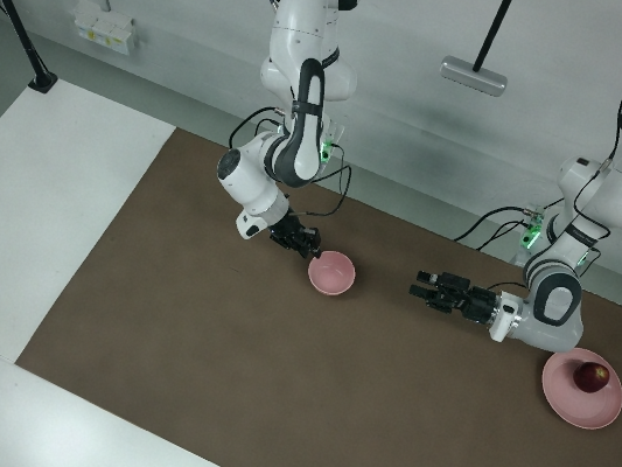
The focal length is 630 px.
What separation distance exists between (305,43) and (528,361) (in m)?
0.96

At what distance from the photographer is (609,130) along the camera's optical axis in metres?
2.00

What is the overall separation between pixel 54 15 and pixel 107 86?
0.38 meters

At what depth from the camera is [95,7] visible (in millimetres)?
2542

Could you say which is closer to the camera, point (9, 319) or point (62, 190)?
point (9, 319)

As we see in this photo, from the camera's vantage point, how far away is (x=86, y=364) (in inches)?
59.09

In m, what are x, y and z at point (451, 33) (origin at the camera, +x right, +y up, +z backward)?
(0.430, 0.616, -1.945)

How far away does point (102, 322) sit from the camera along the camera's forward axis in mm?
1553

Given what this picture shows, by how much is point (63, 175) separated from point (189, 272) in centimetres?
47.0

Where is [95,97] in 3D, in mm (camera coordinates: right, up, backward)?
(-649, 409, -1870)

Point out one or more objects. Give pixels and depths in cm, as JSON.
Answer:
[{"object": "dark red apple", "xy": [589, 383], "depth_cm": 151.4}, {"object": "pink bowl", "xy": [339, 272], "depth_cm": 165.9}]

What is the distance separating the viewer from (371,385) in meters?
1.54

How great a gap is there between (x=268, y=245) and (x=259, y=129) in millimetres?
1203

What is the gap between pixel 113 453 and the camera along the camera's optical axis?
1.42 metres

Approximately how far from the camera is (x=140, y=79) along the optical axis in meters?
2.85

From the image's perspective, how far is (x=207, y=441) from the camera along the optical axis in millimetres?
1445

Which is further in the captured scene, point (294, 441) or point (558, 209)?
point (558, 209)

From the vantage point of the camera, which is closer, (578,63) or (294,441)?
(294,441)
